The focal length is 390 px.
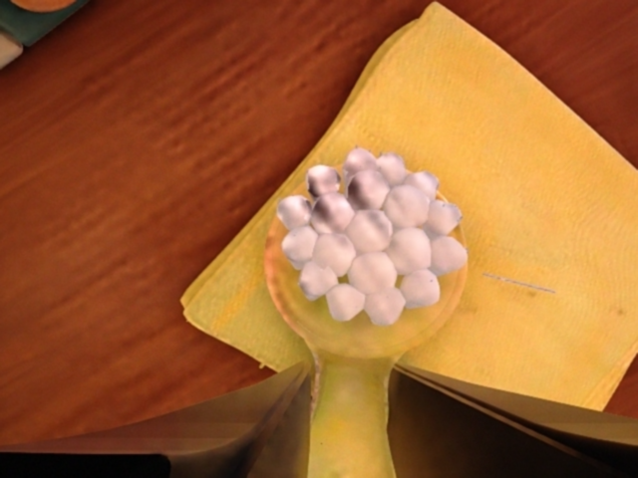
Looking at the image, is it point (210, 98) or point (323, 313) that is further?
point (210, 98)

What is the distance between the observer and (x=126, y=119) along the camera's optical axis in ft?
0.339

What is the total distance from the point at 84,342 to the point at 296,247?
7.9 cm

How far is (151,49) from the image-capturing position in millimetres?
102

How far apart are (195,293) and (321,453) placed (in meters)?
0.051

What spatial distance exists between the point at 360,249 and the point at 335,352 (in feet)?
0.074

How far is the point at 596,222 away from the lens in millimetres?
102

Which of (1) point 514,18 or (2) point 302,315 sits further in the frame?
(1) point 514,18

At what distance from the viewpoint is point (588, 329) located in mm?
103

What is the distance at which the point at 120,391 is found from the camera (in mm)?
109

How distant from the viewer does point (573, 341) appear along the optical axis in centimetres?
10.4

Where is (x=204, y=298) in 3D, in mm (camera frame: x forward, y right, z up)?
(99, -29, -15)

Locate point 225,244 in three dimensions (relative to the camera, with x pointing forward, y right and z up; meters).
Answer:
(0.107, -0.026, -0.002)

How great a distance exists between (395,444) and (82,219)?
9.6 centimetres

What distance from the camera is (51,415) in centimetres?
10.9

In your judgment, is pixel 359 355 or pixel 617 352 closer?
pixel 359 355

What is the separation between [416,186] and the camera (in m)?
0.067
